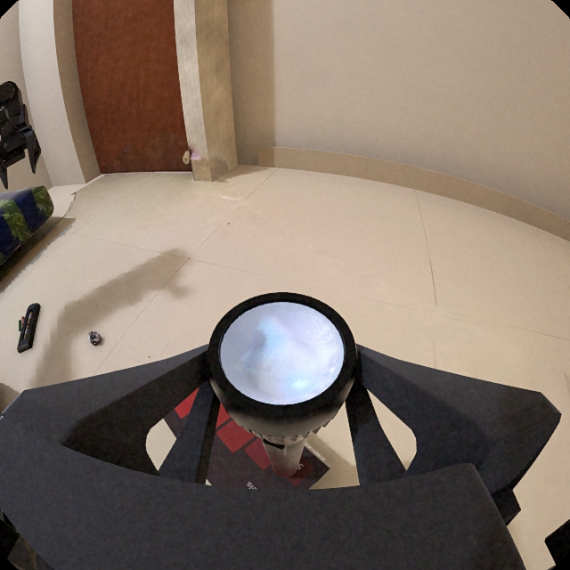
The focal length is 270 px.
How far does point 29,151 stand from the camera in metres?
0.30

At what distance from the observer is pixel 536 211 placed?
0.81m

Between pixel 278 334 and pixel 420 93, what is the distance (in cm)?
111.7

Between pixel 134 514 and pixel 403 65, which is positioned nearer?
pixel 134 514

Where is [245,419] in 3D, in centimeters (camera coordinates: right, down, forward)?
(-1.1, 3.6, 6.6)

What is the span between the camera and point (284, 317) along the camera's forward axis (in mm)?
93

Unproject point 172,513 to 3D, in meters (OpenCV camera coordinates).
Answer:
(-0.011, 0.022, 0.018)

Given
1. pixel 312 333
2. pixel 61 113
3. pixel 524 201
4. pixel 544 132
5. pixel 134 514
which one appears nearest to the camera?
pixel 134 514

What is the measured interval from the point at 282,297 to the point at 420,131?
111.3 centimetres

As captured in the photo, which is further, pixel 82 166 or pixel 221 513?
pixel 82 166

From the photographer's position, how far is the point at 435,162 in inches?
35.85

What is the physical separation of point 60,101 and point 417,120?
1.87m

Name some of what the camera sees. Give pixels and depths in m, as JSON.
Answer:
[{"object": "long black flashlight", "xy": [287, 377], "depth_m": 0.088}]

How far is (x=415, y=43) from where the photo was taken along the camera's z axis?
615mm

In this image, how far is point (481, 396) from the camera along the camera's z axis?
33mm

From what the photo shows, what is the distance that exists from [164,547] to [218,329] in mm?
69

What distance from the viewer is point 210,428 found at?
7.9 centimetres

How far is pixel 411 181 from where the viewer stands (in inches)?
39.24
